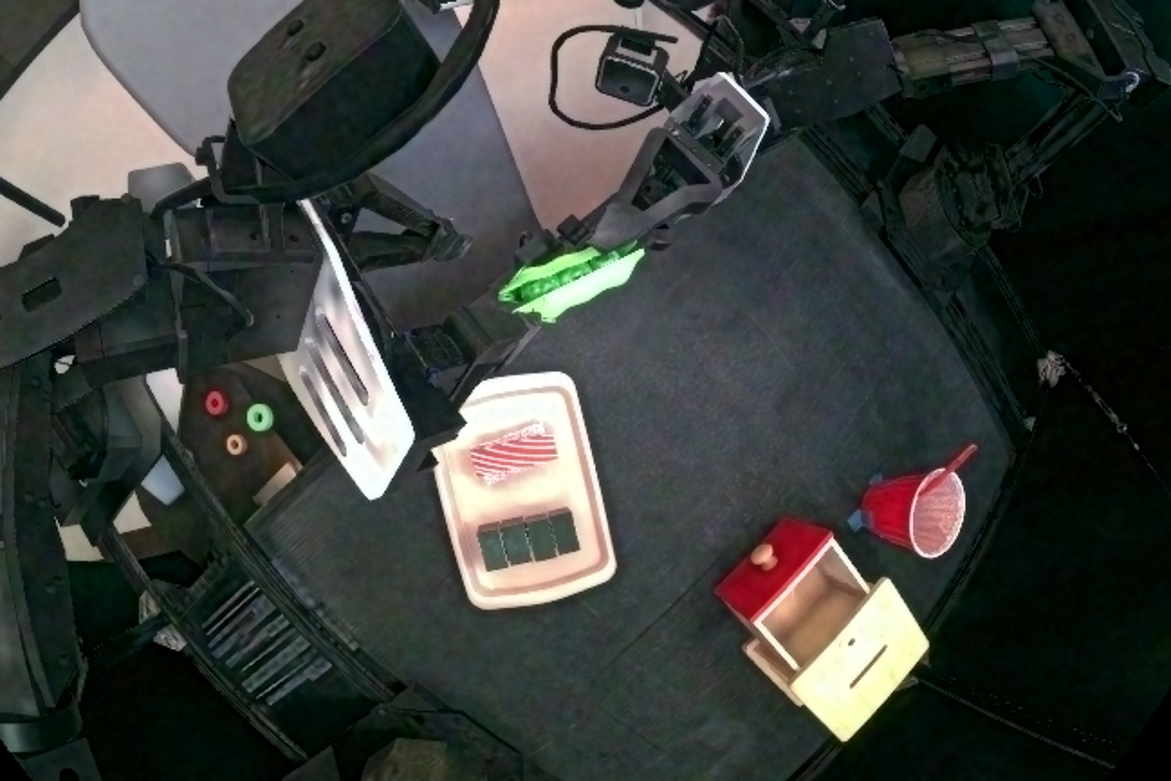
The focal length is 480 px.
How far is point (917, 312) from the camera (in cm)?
55.4
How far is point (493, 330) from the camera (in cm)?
17.1
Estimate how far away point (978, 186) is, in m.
0.428
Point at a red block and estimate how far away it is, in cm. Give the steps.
Position in the image: (520, 455)
Endpoints: (473, 463), (555, 445)
Size in the image = sqrt((555 - 473)^2 + (463 - 445)^2) = 84 px
Actual size ≈ 7.6 cm
Depth = focal length * actual size / size in the image = 480 * 7.6 / 84 = 43.4 cm
